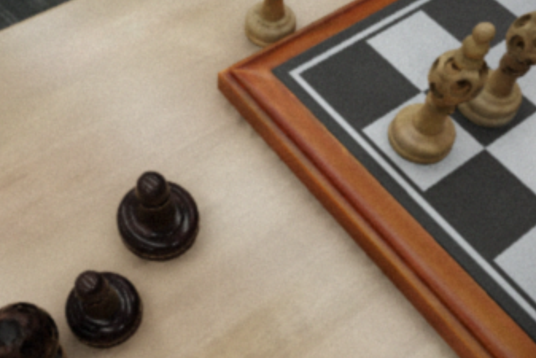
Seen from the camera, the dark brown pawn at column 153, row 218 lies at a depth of 9 inches.
